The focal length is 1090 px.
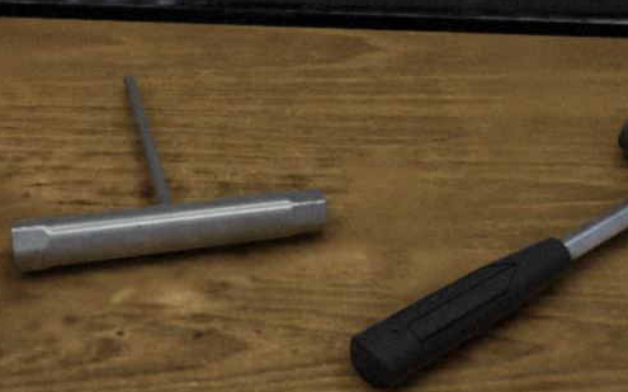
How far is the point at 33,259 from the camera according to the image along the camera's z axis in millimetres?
338

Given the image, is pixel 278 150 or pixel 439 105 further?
pixel 439 105

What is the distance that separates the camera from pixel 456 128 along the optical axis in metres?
0.421

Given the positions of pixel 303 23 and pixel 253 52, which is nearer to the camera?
pixel 253 52

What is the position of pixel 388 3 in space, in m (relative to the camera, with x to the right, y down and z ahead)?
(0.033, -0.086, 0.486)

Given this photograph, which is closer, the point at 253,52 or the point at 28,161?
the point at 28,161

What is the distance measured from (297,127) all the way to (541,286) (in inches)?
4.69

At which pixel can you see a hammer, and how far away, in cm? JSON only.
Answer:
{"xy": [454, 312], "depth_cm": 32.3}

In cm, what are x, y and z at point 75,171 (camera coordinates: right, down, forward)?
(-8.4, -0.9, 38.7)

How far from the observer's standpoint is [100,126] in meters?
0.409

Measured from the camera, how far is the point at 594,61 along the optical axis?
464mm

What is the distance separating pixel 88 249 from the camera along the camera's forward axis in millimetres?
342

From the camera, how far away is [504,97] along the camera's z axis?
0.440 metres

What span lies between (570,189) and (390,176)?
0.215ft

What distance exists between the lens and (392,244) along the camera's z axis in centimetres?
36.7

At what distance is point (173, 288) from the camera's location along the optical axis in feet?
1.133

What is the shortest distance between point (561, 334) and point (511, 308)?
18 mm

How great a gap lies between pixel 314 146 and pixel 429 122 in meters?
0.049
